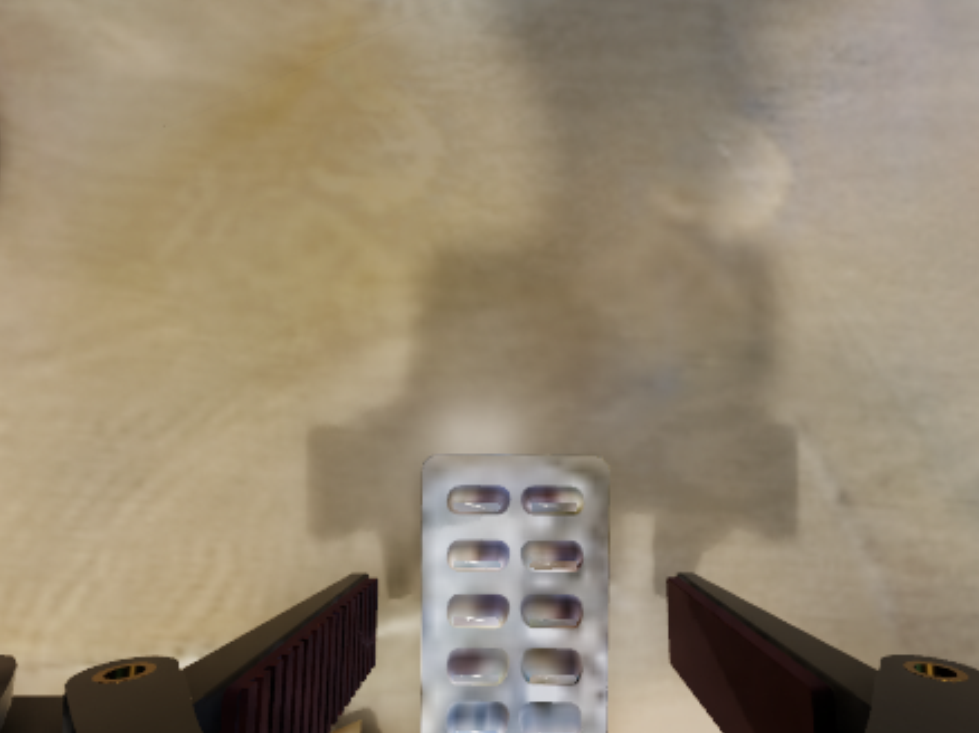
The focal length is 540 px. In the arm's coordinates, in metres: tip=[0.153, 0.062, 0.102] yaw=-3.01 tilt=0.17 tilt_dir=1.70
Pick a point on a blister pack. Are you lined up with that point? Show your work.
Blister pack: pixel (497, 649)
Going straight down, the gripper lands at: (521, 581)
Error right in the image ≈ -0.007 m
Error up in the image ≈ -0.021 m
Image right, in the arm's axes = (cos(yaw), sin(yaw)) = (cos(-3.01), sin(-3.01)) = (-0.991, -0.131)
Image up, in the arm's axes = (-sin(yaw), cos(yaw)) = (0.131, -0.991)
Move = error right × image right + error up × image up = -0.007 × (-0.991, -0.131) + (-0.021) × (0.131, -0.991) = (0.004, 0.022) m
Goal = tip + move = (0.153, 0.062) + (0.004, 0.022) = (0.157, 0.084) m
Length of the move = √(0.004² + 0.022²) = 0.022 m
Lined up (within 0.02 m)? 0.022 ≥ 0.02, so no
